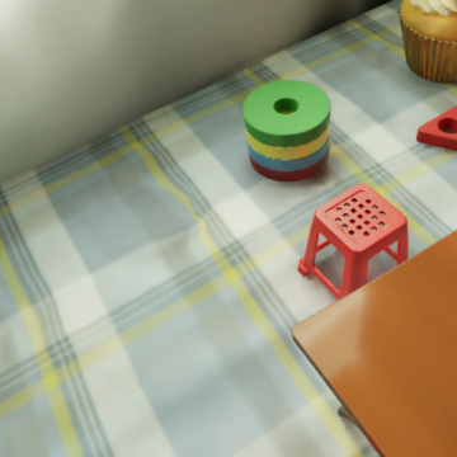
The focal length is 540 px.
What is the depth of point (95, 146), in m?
0.32
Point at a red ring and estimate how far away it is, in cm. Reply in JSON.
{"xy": [293, 175], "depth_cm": 28.2}
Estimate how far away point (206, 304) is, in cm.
24.3
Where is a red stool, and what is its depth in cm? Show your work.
Pixel: (356, 272)
Endpoints: (327, 202), (368, 270)
Apparent size = √((368 - 327)² + (270 - 202)²) = 79 px
Actual size ≈ 3.2 cm
Distance from the camera = focal length · actual size / apparent size = 540 · 3.2 / 79 = 21.9 cm
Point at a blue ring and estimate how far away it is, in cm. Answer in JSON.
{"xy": [292, 165], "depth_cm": 27.6}
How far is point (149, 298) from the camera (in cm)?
24.7
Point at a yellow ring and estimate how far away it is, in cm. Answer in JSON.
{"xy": [286, 154], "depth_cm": 26.9}
